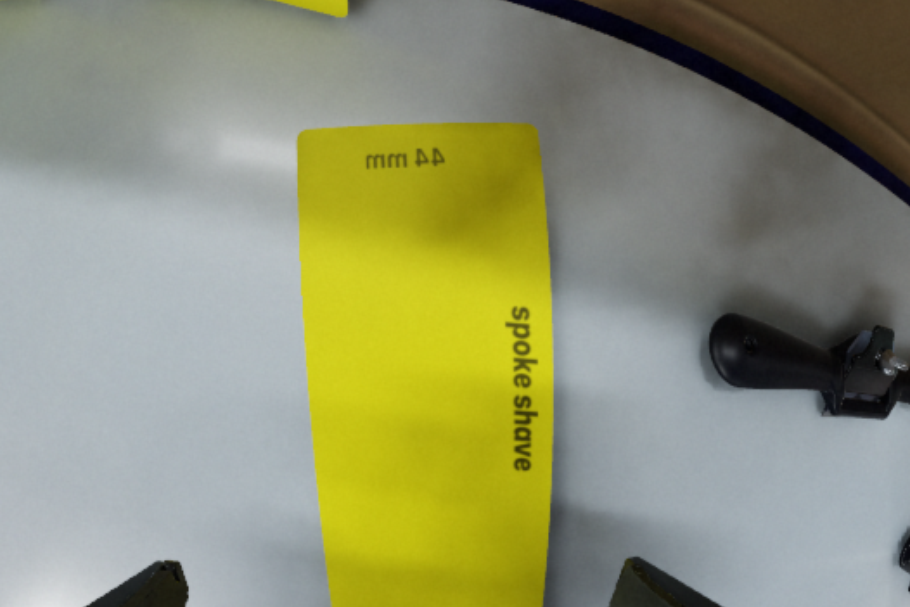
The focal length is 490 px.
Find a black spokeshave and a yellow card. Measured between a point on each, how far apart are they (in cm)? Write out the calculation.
Black spokeshave: pixel (876, 376), depth ≈ 14.1 cm
Yellow card: pixel (417, 249), depth ≈ 14.5 cm
Difference in the image plane ≈ 21.0 cm
Depth difference = 14.5 - 14.1 = 0.4 cm
Distance = sqrt(difference in the image plane^2 + depth difference^2) = sqrt(21.0^2 + 0.4^2) = 21.0 cm
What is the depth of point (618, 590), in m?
0.080
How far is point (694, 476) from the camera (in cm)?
15.2
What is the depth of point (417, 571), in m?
0.149
